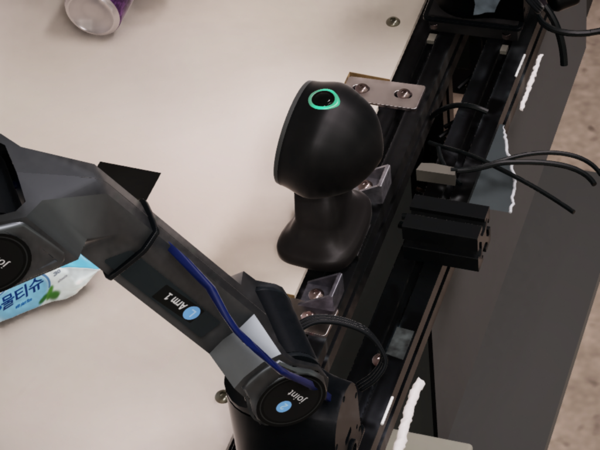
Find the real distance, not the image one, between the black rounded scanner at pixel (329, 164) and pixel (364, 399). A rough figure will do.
About 19 cm

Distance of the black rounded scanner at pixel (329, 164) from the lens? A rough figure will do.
About 174 cm

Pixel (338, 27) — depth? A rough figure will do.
About 206 cm

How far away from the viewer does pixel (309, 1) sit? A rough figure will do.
About 209 cm

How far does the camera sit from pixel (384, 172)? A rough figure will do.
About 189 cm

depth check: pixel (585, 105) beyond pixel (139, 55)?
Yes

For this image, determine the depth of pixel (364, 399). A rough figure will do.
About 175 cm

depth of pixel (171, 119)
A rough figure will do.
About 198 cm

